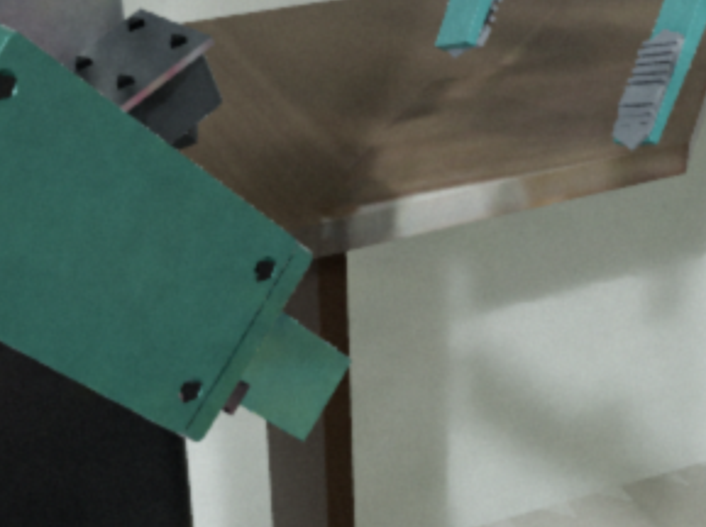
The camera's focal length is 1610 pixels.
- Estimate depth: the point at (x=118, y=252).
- Around 28.1 centimeters.
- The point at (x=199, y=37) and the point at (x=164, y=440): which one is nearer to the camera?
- Pretty sure it's the point at (x=199, y=37).
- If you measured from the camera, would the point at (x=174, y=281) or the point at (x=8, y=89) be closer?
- The point at (x=8, y=89), by the look of it.
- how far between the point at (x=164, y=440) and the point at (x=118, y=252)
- I'd say 52.0 centimeters.
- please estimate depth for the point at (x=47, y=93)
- Depth: 25.9 centimeters.
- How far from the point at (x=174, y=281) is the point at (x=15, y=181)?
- Approximately 4.2 centimeters.
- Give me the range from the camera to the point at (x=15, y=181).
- It's 26.1 centimeters away.
